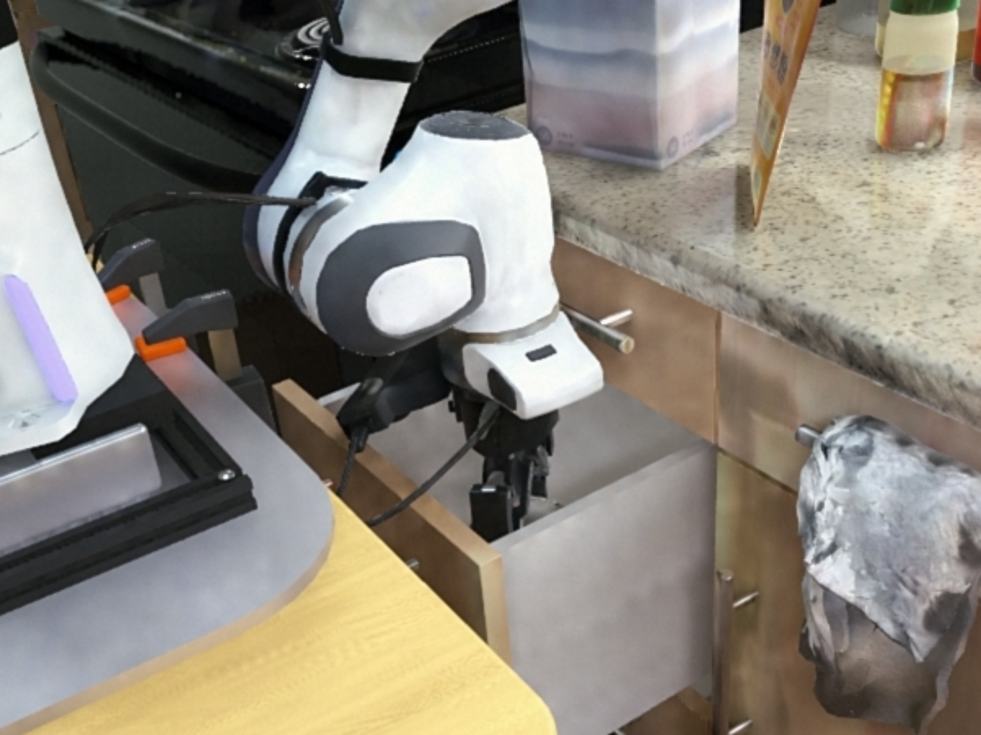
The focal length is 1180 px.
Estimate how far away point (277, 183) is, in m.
0.793
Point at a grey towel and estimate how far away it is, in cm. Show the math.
Pixel: (866, 488)
Opposite edges: (803, 545), (976, 616)
Size in the image = √((976 - 803)² + (616 - 545)²) = 187 px
Physical size ≈ 10.9 cm
Distance = focal length × physical size / size in the image = 1180 × 10.9 / 187 = 68.8 cm
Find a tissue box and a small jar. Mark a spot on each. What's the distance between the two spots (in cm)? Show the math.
Tissue box: pixel (593, 38), depth ≈ 83.2 cm
Small jar: pixel (923, 49), depth ≈ 78.5 cm
Offset across the image ≈ 21.4 cm
Depth offset = 83.2 - 78.5 = 4.7 cm
Straight-line distance = √(offset across the image² + depth offset²) = √(21.4² + 4.7²) = 21.9 cm
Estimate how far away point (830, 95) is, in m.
0.948
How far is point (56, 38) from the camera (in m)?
1.440
